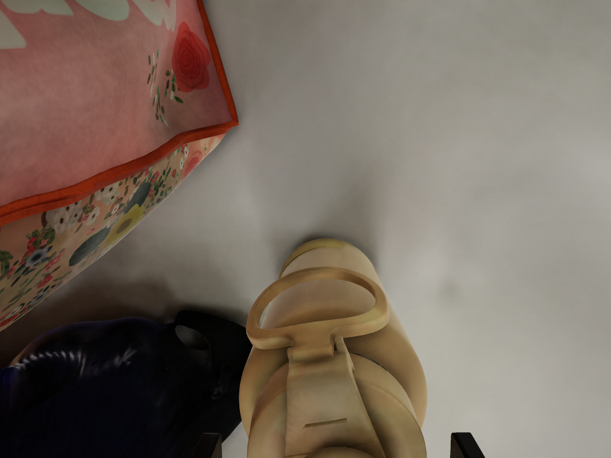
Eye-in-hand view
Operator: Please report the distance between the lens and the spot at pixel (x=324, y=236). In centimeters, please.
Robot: 38.4 cm
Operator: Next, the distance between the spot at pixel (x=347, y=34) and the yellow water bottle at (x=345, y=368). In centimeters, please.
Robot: 30.2 cm
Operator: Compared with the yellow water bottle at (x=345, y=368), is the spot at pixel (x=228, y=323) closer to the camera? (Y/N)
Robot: N
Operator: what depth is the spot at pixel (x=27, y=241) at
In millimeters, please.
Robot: 180 mm
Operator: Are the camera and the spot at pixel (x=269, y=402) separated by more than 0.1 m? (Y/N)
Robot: Y
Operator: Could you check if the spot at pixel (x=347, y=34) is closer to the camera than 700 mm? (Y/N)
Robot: Y
